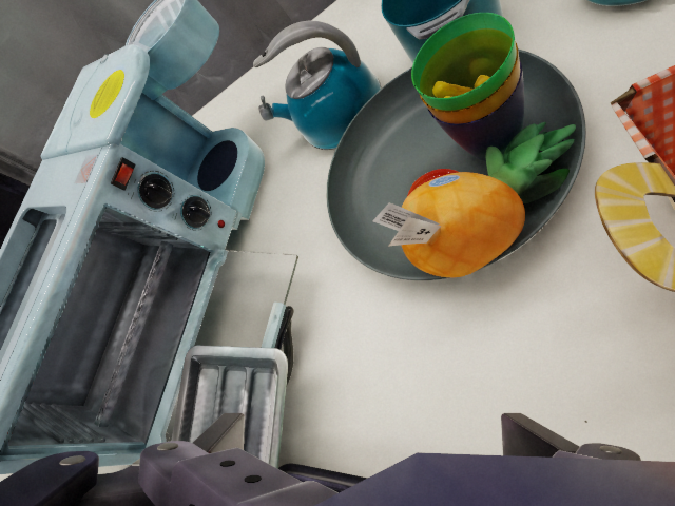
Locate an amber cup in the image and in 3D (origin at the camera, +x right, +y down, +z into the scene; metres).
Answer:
(460, 115), at (0.095, -0.106, 0.308)

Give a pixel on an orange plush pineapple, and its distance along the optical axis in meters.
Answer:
[477,231], 0.276 meters

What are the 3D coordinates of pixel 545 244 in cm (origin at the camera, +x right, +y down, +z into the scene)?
(17.6, -0.8, 33.8)

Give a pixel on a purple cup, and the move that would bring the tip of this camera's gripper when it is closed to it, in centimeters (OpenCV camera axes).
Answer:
(499, 130), offset (12.1, -16.6, 18.4)

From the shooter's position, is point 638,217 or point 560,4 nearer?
point 638,217

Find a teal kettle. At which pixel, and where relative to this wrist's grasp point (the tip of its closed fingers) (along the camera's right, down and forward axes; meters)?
[339, 91], offset (-0.010, -0.254, 0.321)

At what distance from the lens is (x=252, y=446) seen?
371 mm

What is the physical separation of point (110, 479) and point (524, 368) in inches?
11.99

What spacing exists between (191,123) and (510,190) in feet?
1.552

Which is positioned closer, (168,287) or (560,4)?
(560,4)

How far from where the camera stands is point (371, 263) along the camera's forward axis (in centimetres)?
39.5

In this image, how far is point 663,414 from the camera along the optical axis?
262 mm

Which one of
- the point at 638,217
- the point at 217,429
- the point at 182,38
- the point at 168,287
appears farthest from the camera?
the point at 168,287

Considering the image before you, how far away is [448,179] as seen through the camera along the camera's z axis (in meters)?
0.302

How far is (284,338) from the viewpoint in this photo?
42.9 cm

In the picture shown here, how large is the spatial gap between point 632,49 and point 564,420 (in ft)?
1.064

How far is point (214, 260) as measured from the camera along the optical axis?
0.503 m

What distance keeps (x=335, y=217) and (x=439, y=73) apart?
173mm

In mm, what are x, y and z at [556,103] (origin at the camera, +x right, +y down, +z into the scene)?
(196, -134, 358)

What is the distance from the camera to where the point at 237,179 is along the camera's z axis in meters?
0.537

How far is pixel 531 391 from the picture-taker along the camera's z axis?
30.7 cm
